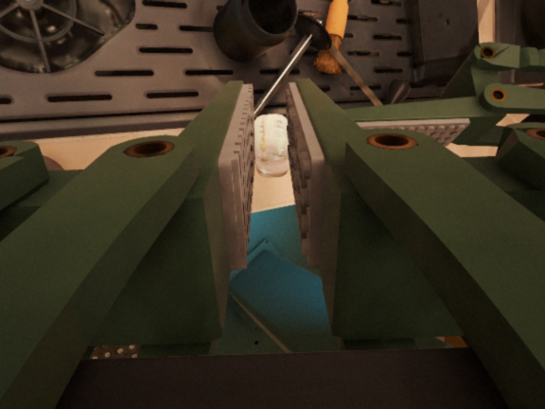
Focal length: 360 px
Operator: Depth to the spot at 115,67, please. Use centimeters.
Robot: 28.4 centimeters
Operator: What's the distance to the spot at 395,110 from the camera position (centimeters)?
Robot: 14.4 centimeters
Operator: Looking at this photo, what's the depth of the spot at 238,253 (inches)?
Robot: 2.5 inches
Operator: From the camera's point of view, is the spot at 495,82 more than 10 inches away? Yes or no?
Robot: no
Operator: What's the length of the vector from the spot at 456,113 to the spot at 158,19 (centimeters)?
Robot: 25.3 centimeters
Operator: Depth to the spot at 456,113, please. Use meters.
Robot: 0.144 meters
